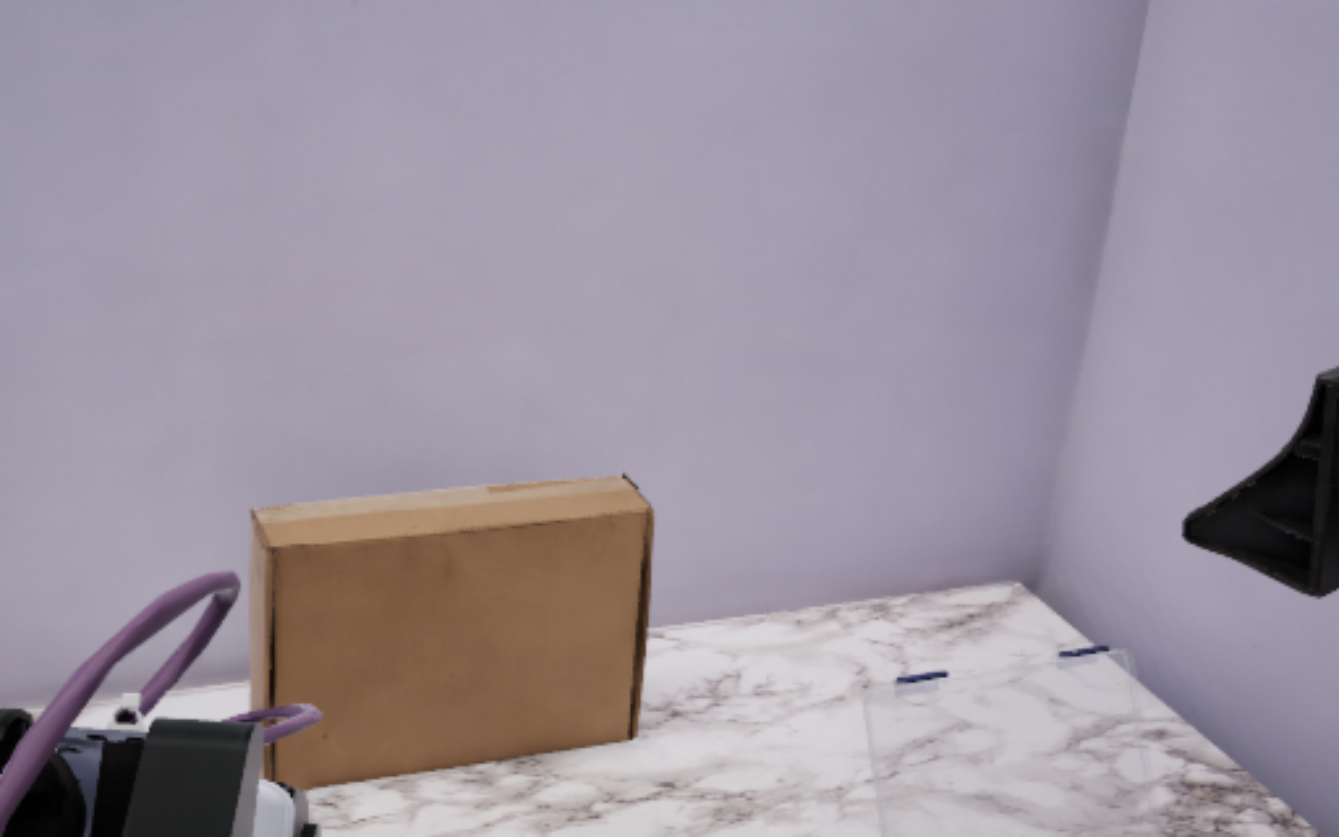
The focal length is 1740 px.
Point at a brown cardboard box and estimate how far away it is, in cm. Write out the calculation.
Pixel: (406, 631)
Opposite edges: (249, 650), (648, 614)
Apparent size = √((648 - 249)² + (650 - 614)²) = 401 px
True size ≈ 27.2 cm
Distance = focal length × true size / apparent size = 1740 × 27.2 / 401 = 118.0 cm
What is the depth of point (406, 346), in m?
1.238
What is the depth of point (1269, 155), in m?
1.265
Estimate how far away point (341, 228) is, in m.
1.186
